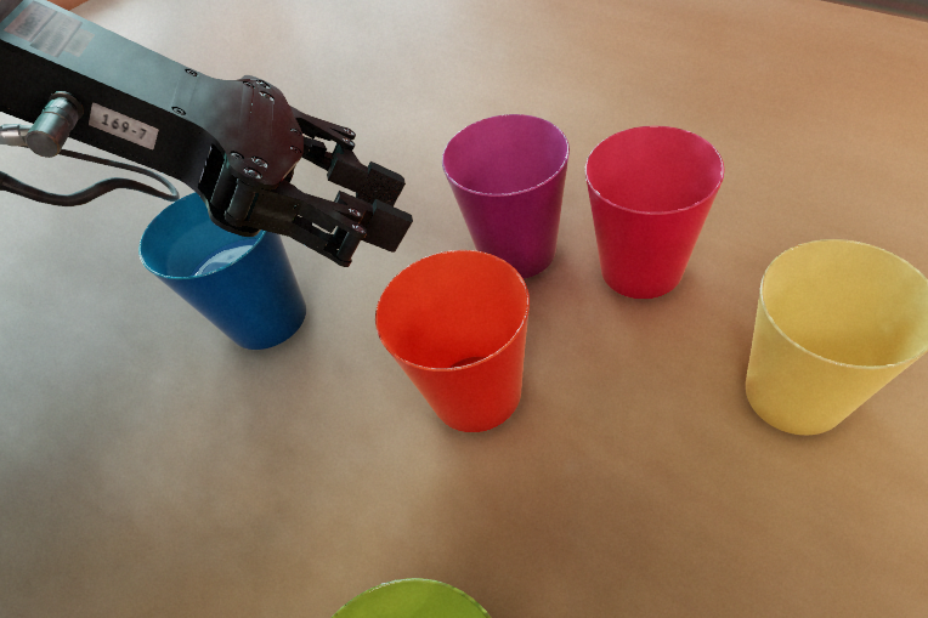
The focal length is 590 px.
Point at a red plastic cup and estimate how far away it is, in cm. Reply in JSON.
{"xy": [462, 369], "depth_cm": 26.4}
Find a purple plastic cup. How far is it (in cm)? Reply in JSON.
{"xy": [503, 190], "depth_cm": 40.2}
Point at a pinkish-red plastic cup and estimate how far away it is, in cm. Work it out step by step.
Location: (673, 179)
Edge pixels: (607, 283), (672, 127)
Span in the image = √((672 − 607)² + (283 − 127)²) = 169 px
Actual span ≈ 9.8 cm
Depth = focal length × actual span / span in the image = 590 × 9.8 / 169 = 34.2 cm
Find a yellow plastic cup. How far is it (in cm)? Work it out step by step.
Location: (801, 381)
Edge pixels: (773, 261), (878, 390)
Span in the image = √((878 − 773)² + (390 − 261)²) = 166 px
Actual span ≈ 7.5 cm
Depth = focal length × actual span / span in the image = 590 × 7.5 / 166 = 26.7 cm
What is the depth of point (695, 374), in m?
0.344
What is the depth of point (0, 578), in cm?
31.7
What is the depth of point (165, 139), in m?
0.217
